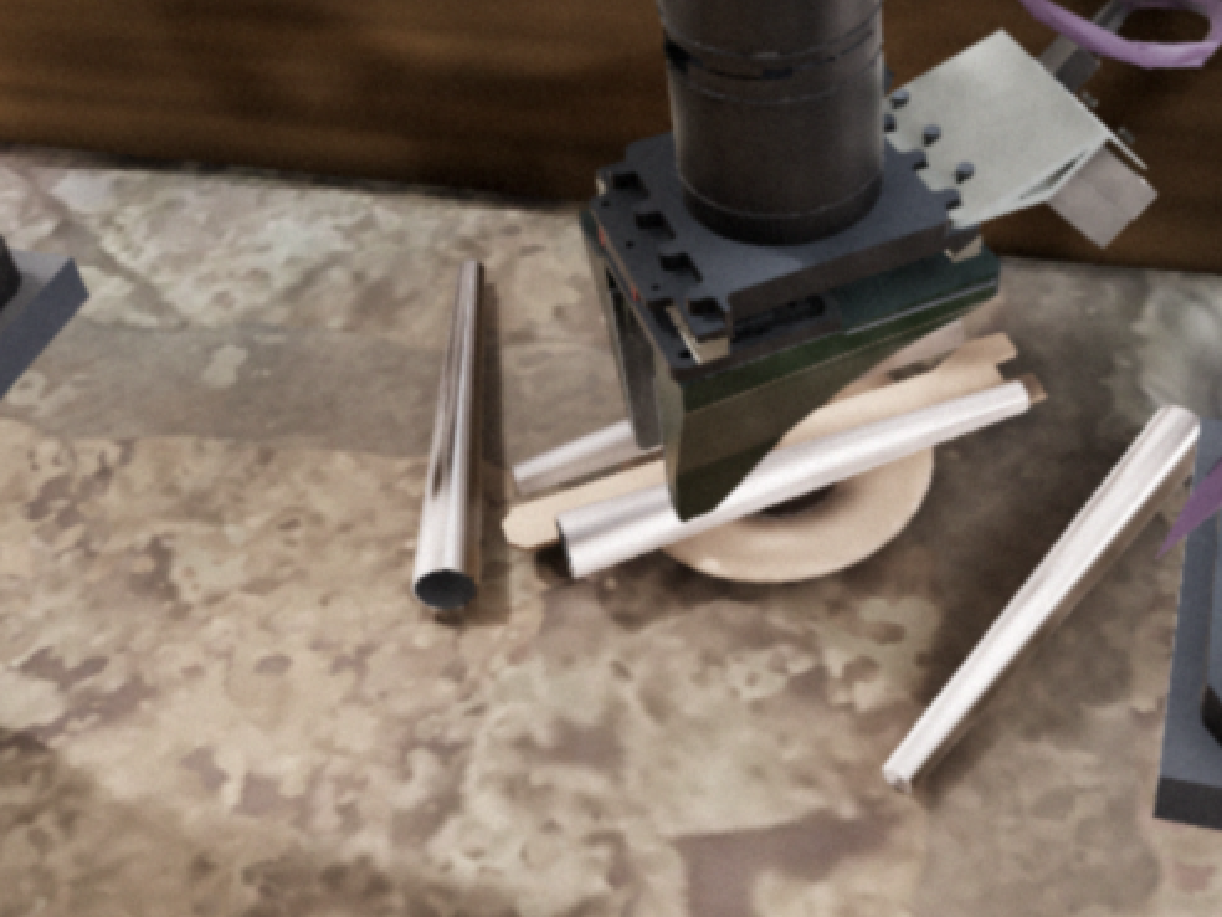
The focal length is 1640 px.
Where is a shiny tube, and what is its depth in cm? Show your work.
Pixel: (637, 523)
Endpoints: (561, 546), (1027, 409)
Apparent size = √((1027 - 561)² + (546 - 409)²) = 486 px
Real size ≈ 15.9 cm
Depth = focal length × real size / apparent size = 1640 × 15.9 / 486 = 53.7 cm
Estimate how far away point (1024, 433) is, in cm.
55.3
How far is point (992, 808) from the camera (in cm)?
45.3
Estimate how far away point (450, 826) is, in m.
0.46
